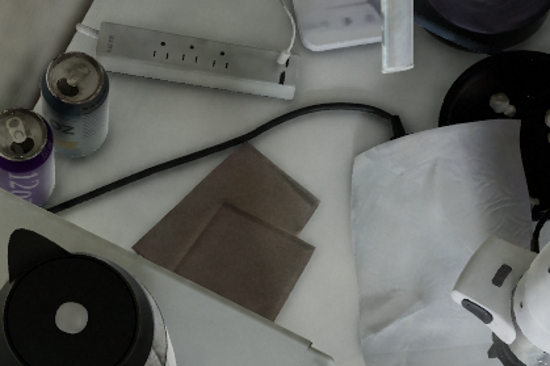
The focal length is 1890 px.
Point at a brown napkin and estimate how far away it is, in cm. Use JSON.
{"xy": [240, 175], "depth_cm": 189.6}
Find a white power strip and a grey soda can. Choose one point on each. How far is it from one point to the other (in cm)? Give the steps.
White power strip: at (151, 57), depth ≈ 189.4 cm
Grey soda can: at (67, 84), depth ≈ 180.0 cm
Difference in the image plane ≈ 9.1 cm
Depth difference = 189.4 - 180.0 = 9.4 cm
Total distance = sqrt(difference in the image plane^2 + depth difference^2) = sqrt(9.1^2 + 9.4^2) = 13.1 cm
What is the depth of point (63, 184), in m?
1.889
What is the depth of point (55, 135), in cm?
185.3
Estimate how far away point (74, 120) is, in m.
1.803
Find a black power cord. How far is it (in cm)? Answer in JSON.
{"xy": [401, 131], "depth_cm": 190.0}
